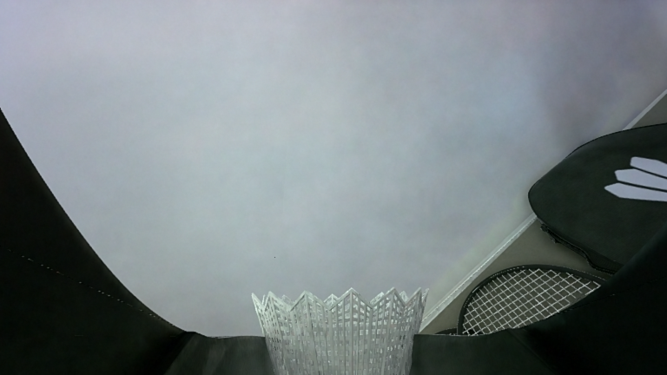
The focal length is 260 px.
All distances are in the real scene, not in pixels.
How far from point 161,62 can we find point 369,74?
28.0 centimetres

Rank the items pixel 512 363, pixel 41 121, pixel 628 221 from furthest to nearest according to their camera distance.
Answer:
pixel 41 121 → pixel 628 221 → pixel 512 363

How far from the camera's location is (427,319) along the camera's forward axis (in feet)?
1.539

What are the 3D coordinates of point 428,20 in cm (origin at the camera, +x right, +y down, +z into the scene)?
(13.6, -23.9, 36.9)

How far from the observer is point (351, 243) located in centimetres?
42.5

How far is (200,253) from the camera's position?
1.299ft

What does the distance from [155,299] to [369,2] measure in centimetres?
54.0

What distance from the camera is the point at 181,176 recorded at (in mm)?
369

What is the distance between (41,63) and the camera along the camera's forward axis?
32.1cm

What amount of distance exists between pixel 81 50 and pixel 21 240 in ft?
1.492

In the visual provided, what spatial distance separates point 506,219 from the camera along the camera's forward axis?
45.3cm

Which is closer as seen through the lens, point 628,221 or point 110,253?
point 628,221

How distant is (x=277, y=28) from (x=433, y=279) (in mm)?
469

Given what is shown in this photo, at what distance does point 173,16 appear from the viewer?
0.329 metres

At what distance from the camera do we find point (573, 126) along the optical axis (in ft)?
1.420

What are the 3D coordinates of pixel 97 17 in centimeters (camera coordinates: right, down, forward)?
(-29.1, -20.9, 31.9)

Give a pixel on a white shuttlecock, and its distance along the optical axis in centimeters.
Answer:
[416,314], 8.2 centimeters

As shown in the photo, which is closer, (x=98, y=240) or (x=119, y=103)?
(x=119, y=103)
